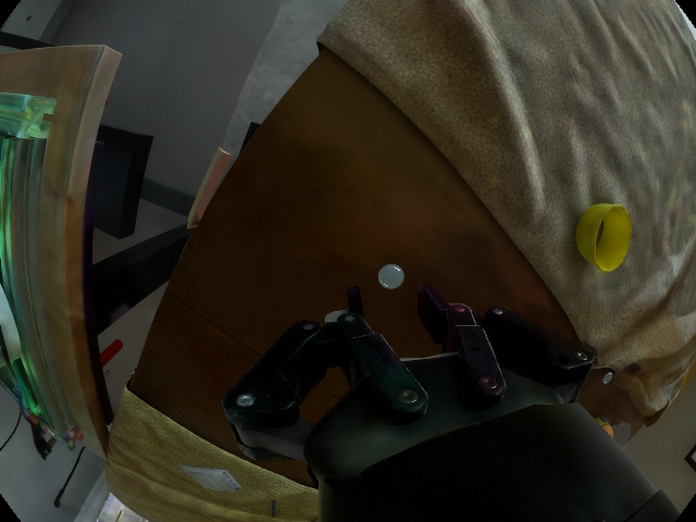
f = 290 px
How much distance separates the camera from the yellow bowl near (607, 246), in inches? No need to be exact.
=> 8
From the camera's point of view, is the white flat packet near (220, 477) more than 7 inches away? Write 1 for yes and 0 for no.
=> 1
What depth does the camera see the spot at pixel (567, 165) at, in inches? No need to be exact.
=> 7
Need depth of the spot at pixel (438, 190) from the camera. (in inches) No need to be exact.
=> 8
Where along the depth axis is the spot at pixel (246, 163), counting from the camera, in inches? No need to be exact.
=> 7
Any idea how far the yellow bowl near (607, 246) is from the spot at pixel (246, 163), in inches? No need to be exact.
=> 12
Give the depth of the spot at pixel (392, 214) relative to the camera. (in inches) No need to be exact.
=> 8
